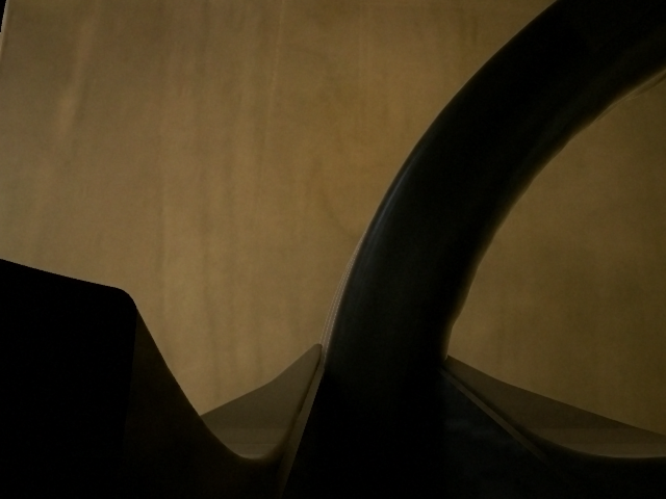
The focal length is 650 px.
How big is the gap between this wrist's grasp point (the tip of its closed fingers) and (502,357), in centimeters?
10.8

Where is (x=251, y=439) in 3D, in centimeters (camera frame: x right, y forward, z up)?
(-0.7, 5.5, -1.6)

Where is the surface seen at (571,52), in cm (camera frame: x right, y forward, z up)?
(3.8, 10.4, 3.2)

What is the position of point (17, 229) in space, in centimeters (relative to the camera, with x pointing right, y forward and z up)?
(-10.0, 20.6, 0.6)

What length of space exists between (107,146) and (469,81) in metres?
0.150

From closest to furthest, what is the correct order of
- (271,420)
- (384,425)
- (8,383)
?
(8,383) < (271,420) < (384,425)

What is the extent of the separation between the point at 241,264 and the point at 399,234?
0.123 meters

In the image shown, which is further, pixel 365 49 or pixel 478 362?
pixel 365 49

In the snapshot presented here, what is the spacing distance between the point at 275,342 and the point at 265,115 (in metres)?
0.081

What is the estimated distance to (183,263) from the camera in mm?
211

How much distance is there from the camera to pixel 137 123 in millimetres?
223

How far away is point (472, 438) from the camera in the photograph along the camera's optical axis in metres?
0.075

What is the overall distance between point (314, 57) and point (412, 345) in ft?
0.566

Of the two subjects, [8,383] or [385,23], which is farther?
[385,23]

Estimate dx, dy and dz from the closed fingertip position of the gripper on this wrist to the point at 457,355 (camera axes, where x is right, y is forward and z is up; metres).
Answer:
(0.035, 0.092, -0.014)

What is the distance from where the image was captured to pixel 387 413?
9.1 cm

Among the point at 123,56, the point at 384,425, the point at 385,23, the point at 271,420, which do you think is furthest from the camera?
the point at 385,23

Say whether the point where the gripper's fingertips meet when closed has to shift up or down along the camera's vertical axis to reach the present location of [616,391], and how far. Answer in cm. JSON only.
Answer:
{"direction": "down", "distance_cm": 2.7}

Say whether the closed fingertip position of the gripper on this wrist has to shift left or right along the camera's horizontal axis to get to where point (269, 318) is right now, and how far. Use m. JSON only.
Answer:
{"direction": "left", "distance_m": 0.027}

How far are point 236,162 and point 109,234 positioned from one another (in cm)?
4.8

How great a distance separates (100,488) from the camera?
0.172 ft

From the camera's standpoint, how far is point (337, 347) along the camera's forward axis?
0.308 feet

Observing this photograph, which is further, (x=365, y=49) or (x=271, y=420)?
(x=365, y=49)

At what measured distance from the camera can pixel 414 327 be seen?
0.305 feet

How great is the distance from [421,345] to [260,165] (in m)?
0.144

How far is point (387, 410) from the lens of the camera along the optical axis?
9.1 cm

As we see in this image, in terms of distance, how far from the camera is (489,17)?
0.260 meters
